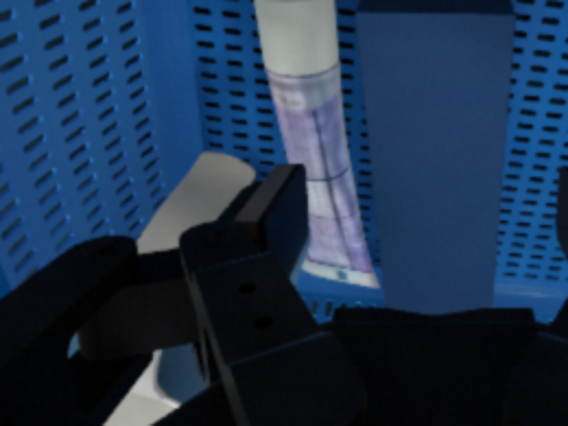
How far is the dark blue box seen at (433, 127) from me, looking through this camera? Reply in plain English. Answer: The dark blue box seen at (433, 127) sits about 206 mm away.
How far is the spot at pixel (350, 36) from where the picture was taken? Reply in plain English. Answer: Estimated at 227 mm.
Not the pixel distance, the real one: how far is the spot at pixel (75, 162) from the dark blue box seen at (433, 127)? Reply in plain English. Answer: About 133 mm.
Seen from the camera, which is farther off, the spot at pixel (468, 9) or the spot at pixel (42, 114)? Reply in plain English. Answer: Probably the spot at pixel (42, 114).
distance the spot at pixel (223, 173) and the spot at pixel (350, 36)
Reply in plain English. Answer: It's about 76 mm.
